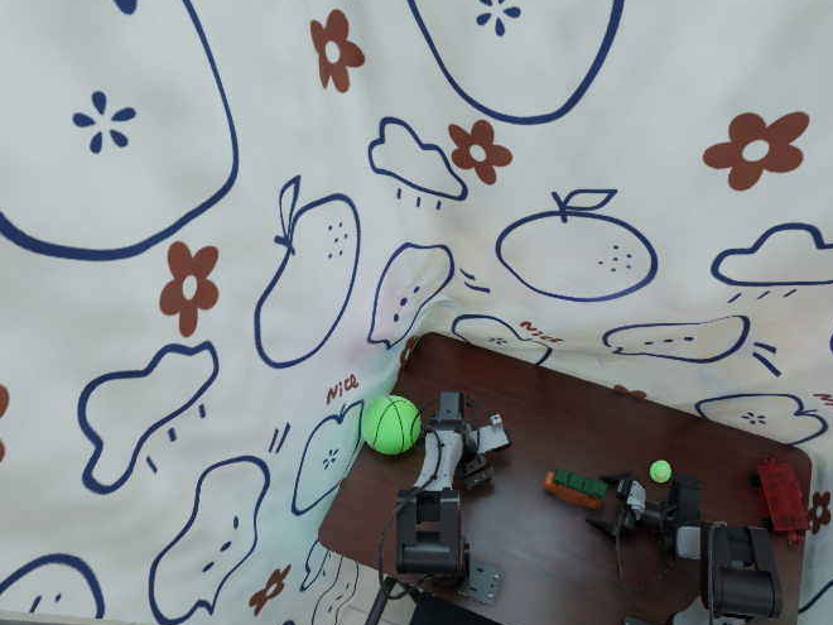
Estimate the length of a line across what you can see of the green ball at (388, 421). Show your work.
Actual span ≈ 13.2 cm
Edges: (384, 453), (393, 395)
Span in the image = √((393 − 384)² + (453 − 395)²) = 59 px
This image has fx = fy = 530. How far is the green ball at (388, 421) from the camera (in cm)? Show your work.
Distance from the camera = focal length × actual span / span in the image = 530 × 13.2 / 59 = 118.6 cm
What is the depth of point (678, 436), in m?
1.268
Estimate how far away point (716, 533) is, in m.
0.782
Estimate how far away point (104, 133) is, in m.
0.484
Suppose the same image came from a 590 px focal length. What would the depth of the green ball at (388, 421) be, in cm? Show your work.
Distance from the camera = focal length × actual span / span in the image = 590 × 13.2 / 59 = 132.0 cm
